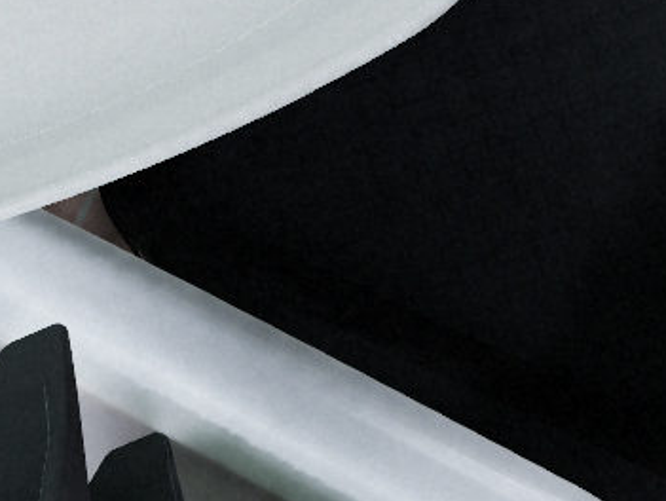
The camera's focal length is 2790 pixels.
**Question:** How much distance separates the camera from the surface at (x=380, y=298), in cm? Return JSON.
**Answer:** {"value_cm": 75.0}

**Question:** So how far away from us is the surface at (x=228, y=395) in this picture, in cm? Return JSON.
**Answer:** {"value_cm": 60.7}

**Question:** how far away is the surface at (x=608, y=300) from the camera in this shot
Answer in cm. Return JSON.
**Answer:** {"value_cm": 73.4}

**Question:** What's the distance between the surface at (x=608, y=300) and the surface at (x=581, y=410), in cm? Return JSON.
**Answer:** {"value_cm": 3.4}

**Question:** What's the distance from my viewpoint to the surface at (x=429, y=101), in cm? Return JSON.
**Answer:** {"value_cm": 76.0}

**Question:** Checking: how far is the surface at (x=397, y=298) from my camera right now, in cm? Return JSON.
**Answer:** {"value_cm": 75.1}

